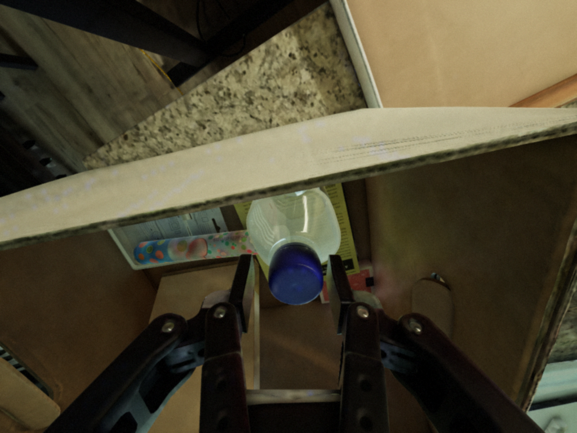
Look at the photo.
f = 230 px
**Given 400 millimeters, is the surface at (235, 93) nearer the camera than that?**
Yep

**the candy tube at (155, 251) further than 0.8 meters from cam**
Nope

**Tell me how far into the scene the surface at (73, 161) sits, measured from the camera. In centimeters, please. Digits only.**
116.9

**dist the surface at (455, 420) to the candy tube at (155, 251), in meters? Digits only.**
0.336

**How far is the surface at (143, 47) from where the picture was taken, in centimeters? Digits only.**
56.9

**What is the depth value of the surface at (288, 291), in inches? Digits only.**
4.8

